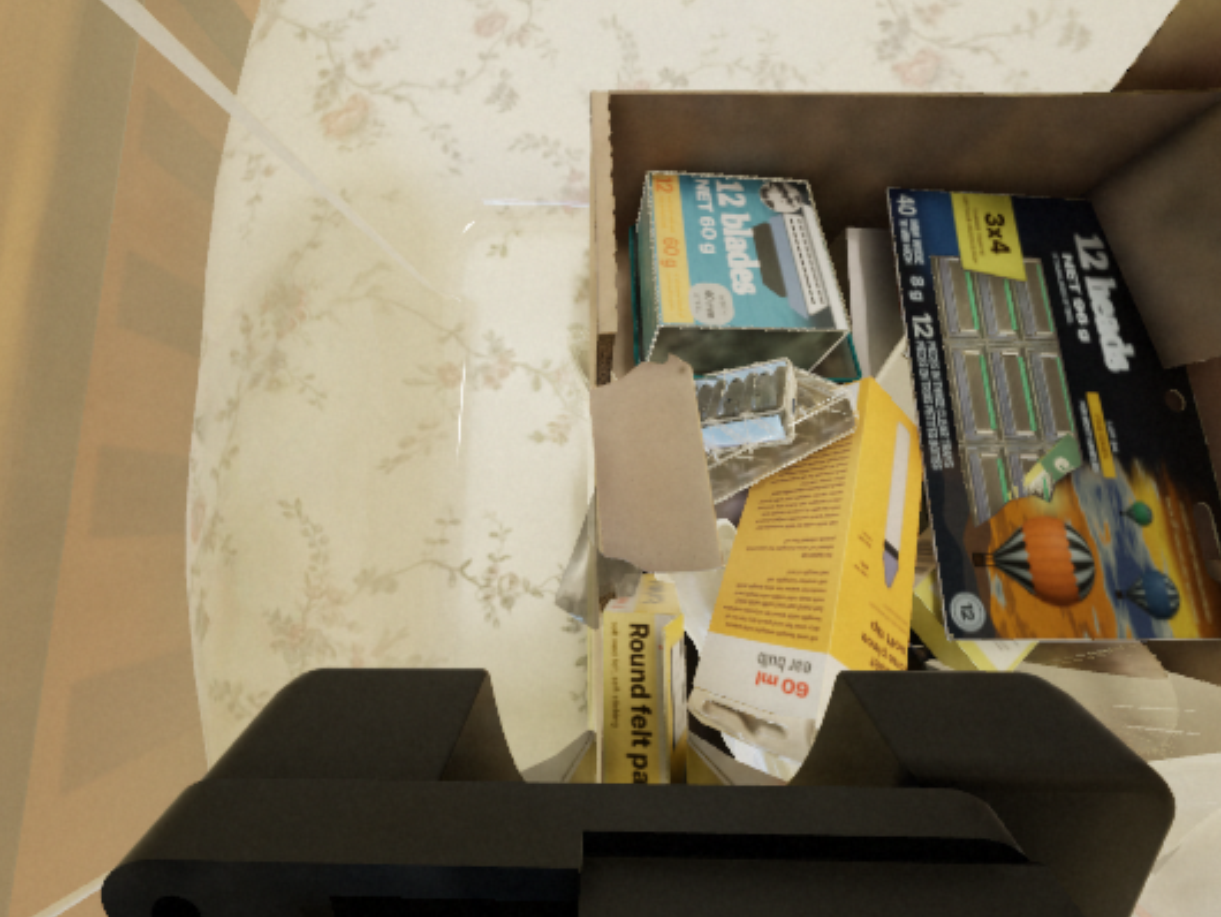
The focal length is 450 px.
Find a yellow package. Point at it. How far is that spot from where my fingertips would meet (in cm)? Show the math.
Where the fingertips would meet: at (633, 743), depth ≈ 13.4 cm
Yellow package: at (641, 673), depth ≈ 12.8 cm
Ahead = object depth - fingertip depth = 12.8 - 13.4 = -0.6 cm
Right of the fingertips ≈ 0.2 cm
Down from the fingertips ≈ -2.4 cm
Distance = sqrt(ahead^2 + right^2 + down^2) = sqrt((-0.6)^2 + 0.2^2 + (-2.4)^2) = 2.5 cm
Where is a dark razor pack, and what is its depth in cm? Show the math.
Pixel: (1060, 510)
Opposite edges: (1037, 196), (1095, 640)
Size in pixels = sqrt((1095 - 1037)^2 + (640 - 196)^2) = 448 px
Real size ≈ 19.9 cm
Depth = focal length * real size / size in pixels = 450 * 19.9 / 448 = 20.0 cm
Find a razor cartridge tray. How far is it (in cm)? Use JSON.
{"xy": [823, 411], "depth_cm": 16.9}
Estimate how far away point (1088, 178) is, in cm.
21.4
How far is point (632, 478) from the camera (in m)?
0.137
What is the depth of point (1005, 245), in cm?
21.3
